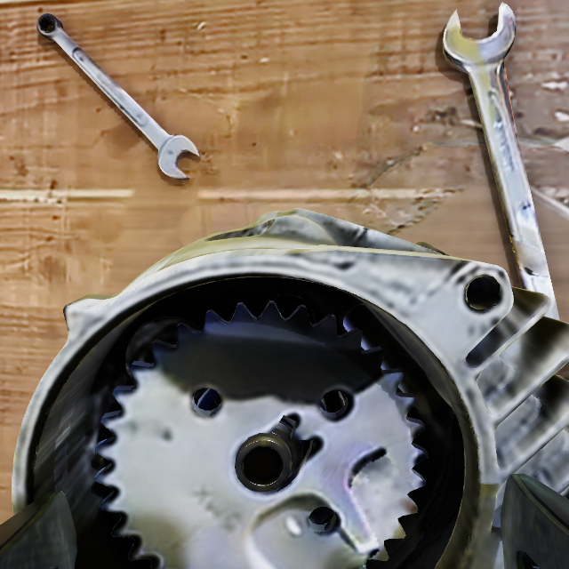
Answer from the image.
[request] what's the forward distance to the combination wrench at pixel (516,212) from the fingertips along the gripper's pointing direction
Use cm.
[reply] ~13.5 cm
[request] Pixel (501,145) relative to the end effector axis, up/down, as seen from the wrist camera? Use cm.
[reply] up: 4.7 cm
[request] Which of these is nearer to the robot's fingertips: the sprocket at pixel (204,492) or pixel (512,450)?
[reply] the sprocket
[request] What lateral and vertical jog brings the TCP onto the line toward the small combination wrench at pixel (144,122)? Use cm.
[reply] left: 6.3 cm and up: 5.4 cm
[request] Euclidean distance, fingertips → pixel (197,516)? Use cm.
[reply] ~2.9 cm
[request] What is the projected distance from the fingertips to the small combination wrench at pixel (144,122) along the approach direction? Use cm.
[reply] ~18.3 cm
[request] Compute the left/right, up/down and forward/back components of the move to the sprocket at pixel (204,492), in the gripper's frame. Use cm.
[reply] left: 1.7 cm, down: 1.1 cm and forward: 1.7 cm
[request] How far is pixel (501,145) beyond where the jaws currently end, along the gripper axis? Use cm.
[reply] ~14.6 cm
